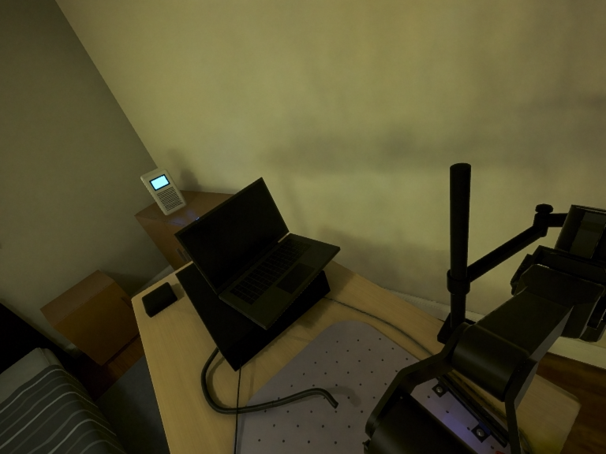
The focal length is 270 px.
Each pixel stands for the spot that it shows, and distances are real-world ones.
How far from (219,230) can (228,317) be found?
0.839 feet

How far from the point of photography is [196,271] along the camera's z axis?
1.010 metres

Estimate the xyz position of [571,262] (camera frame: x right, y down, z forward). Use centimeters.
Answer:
(31.1, 4.2, 31.7)

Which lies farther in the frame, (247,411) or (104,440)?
(104,440)

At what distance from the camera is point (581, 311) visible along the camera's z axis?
0.872 feet

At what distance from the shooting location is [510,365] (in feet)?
0.601

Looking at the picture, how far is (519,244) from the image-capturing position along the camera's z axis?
1.894 ft

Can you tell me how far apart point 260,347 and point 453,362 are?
63.4cm

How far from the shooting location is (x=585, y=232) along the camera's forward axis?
313mm

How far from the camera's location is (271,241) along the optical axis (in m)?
0.968

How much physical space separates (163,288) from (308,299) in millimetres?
619

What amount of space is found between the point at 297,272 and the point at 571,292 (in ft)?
2.046

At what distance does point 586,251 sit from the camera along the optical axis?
1.028 feet

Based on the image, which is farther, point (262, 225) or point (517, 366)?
point (262, 225)

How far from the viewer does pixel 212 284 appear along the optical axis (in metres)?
0.828

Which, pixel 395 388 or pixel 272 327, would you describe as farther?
pixel 272 327

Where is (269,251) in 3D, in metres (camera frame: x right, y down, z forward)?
(-0.118, 0.084, 0.961)

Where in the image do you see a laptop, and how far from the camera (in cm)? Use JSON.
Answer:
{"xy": [245, 225], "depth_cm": 89.5}
